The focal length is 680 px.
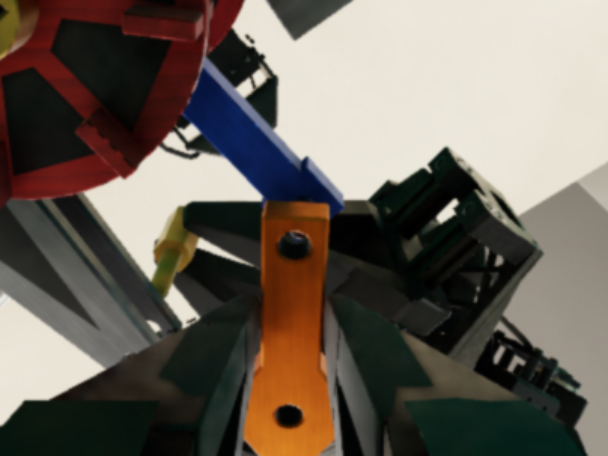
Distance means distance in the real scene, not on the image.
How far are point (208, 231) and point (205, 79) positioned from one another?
80mm

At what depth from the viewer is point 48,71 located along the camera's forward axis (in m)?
0.11

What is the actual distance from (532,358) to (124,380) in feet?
0.76

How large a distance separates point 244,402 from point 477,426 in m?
0.07

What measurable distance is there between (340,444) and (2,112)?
0.08 m

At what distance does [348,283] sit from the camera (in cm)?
23.7

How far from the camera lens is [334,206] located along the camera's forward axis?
0.17 metres

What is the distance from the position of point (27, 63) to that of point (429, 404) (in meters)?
0.08

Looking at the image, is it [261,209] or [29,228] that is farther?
[261,209]

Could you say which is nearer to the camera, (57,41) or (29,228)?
(57,41)

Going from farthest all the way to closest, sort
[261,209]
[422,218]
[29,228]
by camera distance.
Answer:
1. [422,218]
2. [261,209]
3. [29,228]

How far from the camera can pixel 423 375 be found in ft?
0.33

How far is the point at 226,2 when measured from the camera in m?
0.18

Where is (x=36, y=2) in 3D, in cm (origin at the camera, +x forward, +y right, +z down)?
(10.5, -4.0, -3.4)

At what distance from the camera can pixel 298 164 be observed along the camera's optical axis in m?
0.16

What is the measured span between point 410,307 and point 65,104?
0.15 m

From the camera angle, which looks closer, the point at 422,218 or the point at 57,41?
the point at 57,41

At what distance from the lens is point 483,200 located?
0.760 feet

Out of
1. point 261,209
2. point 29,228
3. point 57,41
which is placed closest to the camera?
point 57,41

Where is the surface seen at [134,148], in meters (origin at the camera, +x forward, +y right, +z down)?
(0.114, -0.028, -0.013)

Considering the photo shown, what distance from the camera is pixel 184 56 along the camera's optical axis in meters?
0.11

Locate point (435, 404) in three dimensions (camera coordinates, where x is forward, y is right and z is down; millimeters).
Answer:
(82, 16, 22)

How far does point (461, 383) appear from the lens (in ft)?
0.32
